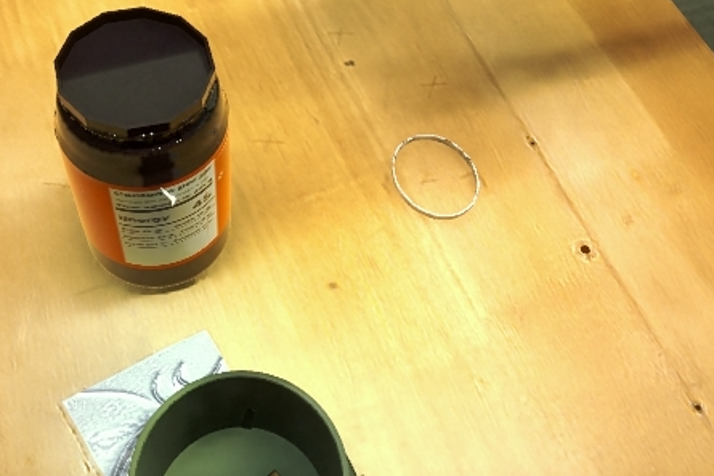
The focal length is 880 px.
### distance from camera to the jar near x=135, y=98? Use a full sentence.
As far as I can tell, the jar near x=135, y=98 is 333 mm from the camera.

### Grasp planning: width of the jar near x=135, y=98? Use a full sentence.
Side to side, the width of the jar near x=135, y=98 is about 67 mm.

